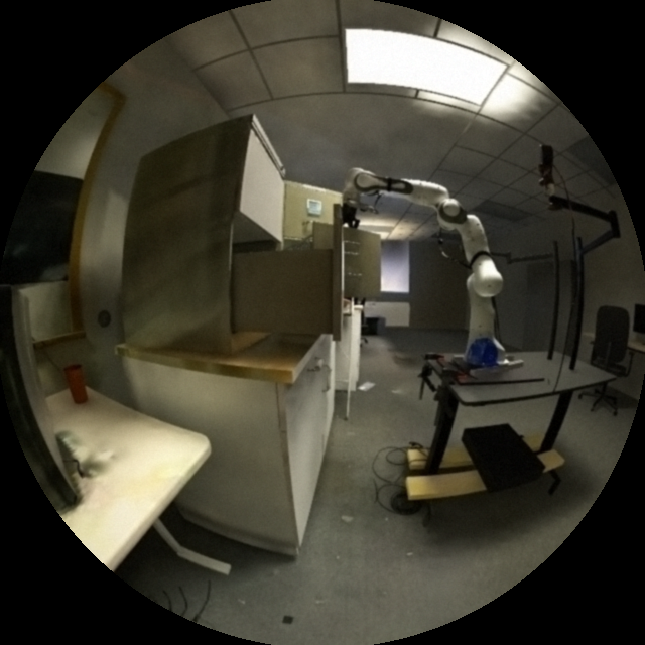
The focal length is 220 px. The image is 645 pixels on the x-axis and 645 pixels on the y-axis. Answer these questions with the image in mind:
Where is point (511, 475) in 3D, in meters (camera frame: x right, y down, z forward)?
(0.885, 0.715, 0.607)

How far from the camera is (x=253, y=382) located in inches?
18.11

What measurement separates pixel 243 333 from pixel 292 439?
30.9 centimetres

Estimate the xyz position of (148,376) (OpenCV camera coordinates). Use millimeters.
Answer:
(-520, 161, 518)

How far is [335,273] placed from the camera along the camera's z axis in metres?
0.47

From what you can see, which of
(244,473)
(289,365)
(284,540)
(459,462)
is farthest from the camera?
(459,462)

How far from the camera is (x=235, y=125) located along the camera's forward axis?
432 millimetres

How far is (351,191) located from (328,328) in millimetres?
778

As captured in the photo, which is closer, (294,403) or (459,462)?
(294,403)

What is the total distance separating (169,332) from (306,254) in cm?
43.2

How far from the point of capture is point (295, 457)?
21.25 inches

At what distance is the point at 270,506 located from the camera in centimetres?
52.2

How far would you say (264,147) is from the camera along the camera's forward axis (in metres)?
0.57

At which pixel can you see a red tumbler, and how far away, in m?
(80,398), 0.400 m

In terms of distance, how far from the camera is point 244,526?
571 millimetres

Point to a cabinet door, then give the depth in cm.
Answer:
(303, 485), 63.9 cm

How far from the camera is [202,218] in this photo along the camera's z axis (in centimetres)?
47.7

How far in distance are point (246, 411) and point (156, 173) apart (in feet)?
2.54

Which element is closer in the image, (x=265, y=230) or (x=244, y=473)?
(x=244, y=473)
